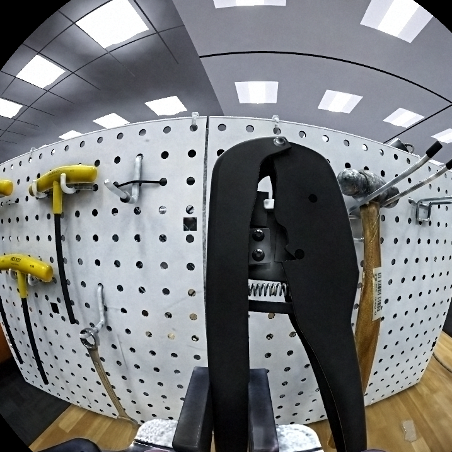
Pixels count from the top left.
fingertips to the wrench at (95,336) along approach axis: 7.0 centimetres
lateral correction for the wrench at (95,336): Left
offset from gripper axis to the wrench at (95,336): 13.2 centimetres to the left / 4.0 centimetres down
